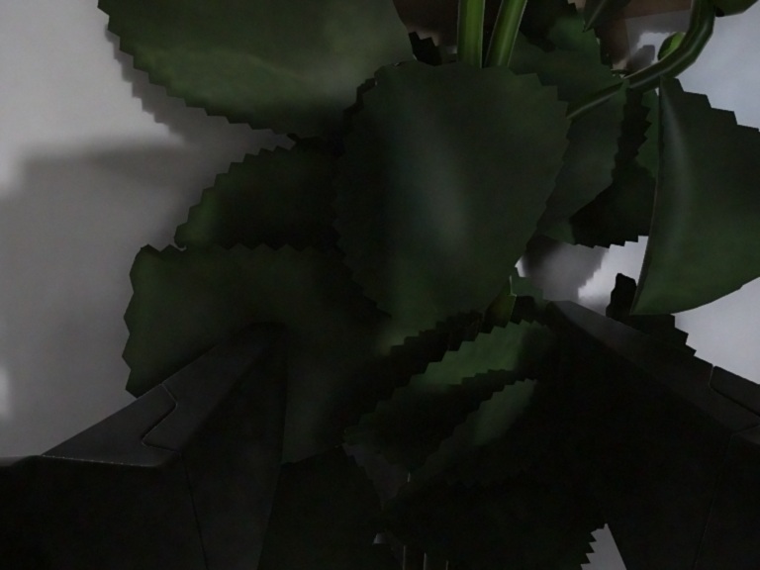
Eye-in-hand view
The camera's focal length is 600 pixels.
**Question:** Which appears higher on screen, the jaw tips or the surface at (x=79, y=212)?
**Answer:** the surface at (x=79, y=212)

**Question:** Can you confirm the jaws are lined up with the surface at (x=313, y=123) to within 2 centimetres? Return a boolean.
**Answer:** false

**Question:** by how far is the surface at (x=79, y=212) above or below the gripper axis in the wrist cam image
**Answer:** 1.4 centimetres up

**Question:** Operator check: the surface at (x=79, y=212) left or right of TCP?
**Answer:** left

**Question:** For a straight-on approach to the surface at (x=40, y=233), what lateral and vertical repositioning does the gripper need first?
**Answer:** 8.3 centimetres left, 1.0 centimetres up

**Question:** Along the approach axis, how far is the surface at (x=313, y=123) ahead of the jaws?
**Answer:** about 0.7 centimetres

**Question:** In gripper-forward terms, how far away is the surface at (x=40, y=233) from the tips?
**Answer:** about 2.8 centimetres

